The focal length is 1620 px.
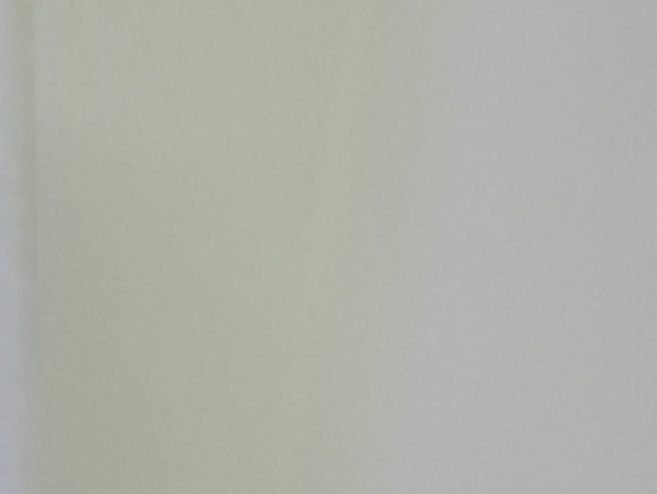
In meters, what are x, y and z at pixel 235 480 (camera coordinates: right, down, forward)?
(-0.006, 0.014, 0.096)

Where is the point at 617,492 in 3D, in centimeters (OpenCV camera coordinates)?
(2.4, 2.0, 13.7)

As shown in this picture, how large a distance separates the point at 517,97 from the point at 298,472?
0.113 ft

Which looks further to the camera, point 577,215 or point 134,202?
point 577,215

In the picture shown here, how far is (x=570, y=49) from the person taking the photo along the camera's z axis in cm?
12.5

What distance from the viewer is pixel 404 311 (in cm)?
10.9

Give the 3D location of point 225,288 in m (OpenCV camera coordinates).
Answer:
(-0.006, 0.002, 0.094)

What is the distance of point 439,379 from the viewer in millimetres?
114

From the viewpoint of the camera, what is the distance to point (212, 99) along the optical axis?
0.092 m

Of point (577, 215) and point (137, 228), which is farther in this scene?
point (577, 215)

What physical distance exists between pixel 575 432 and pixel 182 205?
0.168 ft

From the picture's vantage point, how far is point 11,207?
0.269ft

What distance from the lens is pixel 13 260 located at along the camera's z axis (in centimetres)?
8.2

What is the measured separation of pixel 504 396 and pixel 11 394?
0.048 m

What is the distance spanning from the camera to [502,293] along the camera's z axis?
0.393ft

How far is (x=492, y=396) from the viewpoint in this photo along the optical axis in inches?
4.71

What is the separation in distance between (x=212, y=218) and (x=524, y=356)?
1.51 inches

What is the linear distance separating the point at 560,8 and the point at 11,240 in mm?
56

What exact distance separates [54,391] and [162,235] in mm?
11

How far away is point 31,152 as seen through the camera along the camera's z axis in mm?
81
